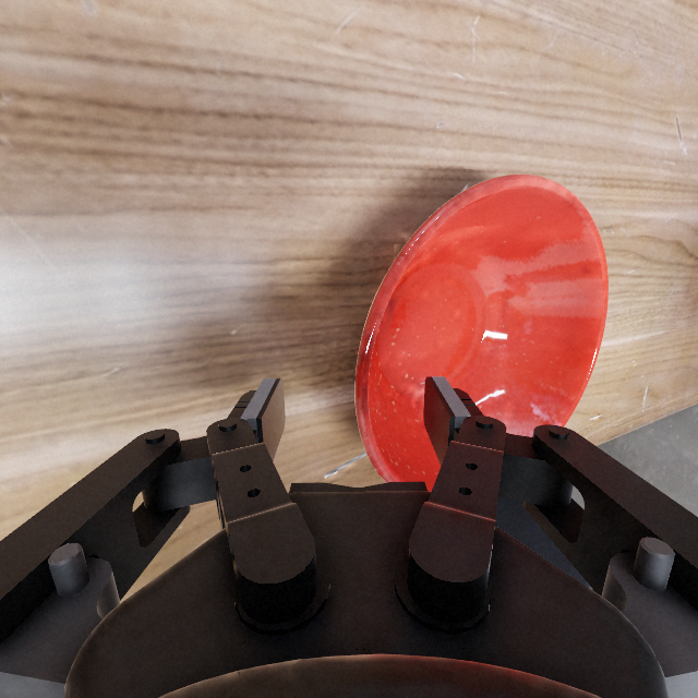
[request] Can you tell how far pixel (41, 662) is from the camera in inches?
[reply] 2.3 inches
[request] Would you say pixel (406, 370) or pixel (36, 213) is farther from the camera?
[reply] pixel (406, 370)
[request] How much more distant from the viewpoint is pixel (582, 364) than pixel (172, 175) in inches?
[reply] 3.2 inches
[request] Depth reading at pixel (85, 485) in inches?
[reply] 3.4 inches
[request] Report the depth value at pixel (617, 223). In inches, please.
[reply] 11.5 inches
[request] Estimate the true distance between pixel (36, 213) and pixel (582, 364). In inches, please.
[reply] 10.6 inches
